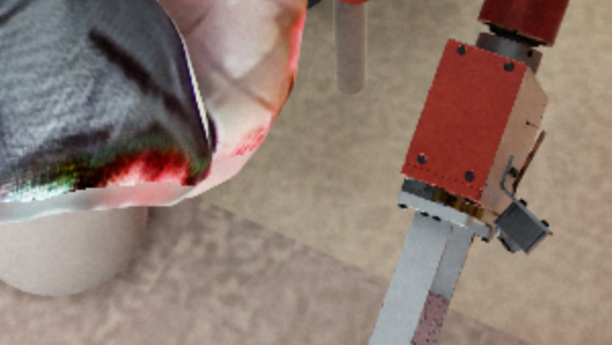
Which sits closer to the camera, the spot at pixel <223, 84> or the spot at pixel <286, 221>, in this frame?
The spot at pixel <223, 84>
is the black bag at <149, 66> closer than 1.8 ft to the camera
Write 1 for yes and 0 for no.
0
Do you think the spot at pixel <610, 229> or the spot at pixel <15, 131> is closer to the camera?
The spot at pixel <15, 131>
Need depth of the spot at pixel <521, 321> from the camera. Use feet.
5.0 ft
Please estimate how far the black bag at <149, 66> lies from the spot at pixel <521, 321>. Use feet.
1.5 ft
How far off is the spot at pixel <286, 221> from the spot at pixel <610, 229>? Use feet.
0.7 ft
